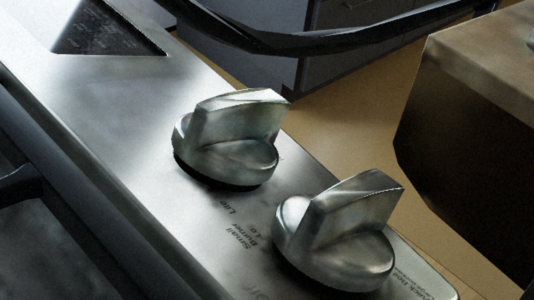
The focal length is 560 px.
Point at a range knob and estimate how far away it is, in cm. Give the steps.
Position in the image: (345, 251)
Opposite edges: (328, 188), (363, 294)
Apparent span = √((363 - 328)² + (294 - 188)²) = 112 px
True span ≈ 4.3 cm
Distance from the camera = focal length × true span / apparent span = 560 × 4.3 / 112 = 21.5 cm
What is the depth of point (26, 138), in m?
0.226
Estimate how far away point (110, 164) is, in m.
0.233
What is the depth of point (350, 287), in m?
0.207
